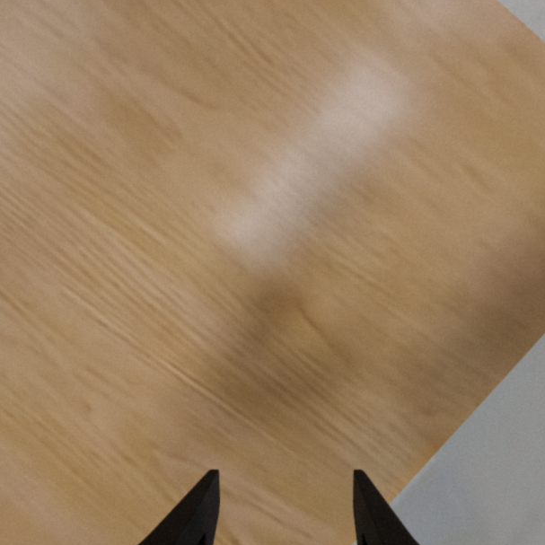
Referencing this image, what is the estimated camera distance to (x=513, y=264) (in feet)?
0.580

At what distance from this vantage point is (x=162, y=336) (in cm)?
21.3

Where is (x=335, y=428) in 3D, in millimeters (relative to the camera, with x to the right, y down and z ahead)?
(43, 96, 216)

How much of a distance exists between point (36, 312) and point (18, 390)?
0.054 m

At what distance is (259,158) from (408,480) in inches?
8.98

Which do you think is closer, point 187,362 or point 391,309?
point 391,309

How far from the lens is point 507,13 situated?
14.1cm

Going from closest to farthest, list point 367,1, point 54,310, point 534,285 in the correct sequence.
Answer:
point 367,1 → point 534,285 → point 54,310

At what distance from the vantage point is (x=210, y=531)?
107 mm

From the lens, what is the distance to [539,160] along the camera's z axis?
0.159 metres

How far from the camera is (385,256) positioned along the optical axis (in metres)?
0.184

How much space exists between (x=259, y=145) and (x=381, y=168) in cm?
7.4

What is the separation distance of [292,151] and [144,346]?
0.153 metres

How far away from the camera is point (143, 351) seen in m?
0.217

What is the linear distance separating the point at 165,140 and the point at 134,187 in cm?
3.4

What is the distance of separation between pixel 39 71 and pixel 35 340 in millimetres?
164

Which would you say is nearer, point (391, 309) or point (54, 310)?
point (391, 309)

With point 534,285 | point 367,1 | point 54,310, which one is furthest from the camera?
point 54,310

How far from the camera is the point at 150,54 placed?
169 millimetres

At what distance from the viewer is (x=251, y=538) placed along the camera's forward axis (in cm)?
24.2

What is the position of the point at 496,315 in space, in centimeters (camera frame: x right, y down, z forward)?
(14.0, 2.4, 18.6)

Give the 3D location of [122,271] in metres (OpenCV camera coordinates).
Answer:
(-0.090, -0.005, 0.205)
